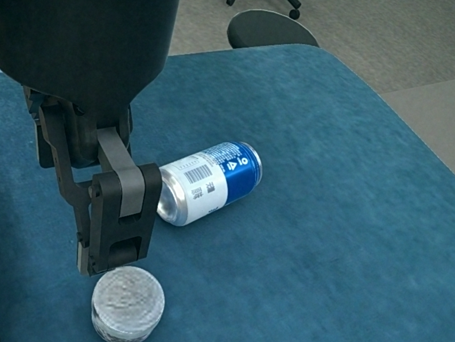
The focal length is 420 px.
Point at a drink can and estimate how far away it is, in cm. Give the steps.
Pixel: (233, 176)
Opposite edges: (196, 153), (217, 209)
Size in pixels = √((217 − 196)² + (209 − 153)²) = 60 px
Physical size ≈ 6.2 cm
Distance = focal length × physical size / size in pixels = 420 × 6.2 / 60 = 43.4 cm
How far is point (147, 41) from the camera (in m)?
0.15
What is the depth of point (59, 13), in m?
0.13
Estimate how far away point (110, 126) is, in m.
0.17
